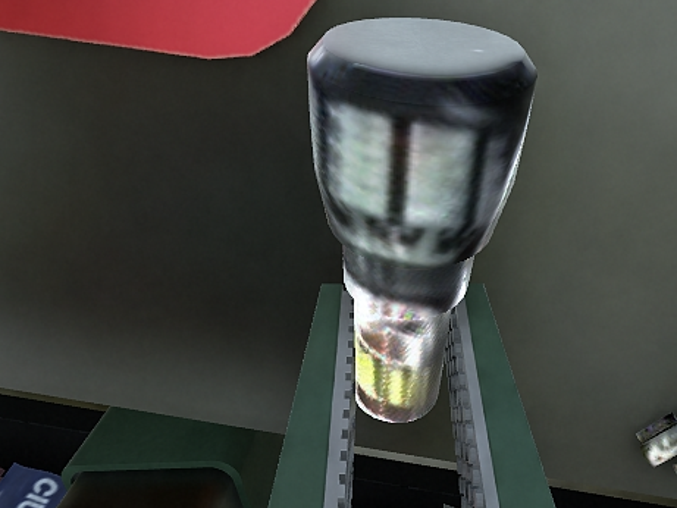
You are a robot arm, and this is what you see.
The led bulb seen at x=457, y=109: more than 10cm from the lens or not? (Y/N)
N
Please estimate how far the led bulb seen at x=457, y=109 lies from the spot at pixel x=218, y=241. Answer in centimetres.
11.3cm
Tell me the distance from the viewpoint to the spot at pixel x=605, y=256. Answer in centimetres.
That's 16.2cm.
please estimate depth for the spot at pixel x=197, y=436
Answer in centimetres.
Estimated at 47.8cm.
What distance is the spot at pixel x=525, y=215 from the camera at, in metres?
Its depth is about 0.160m.
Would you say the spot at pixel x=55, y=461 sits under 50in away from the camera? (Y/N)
N
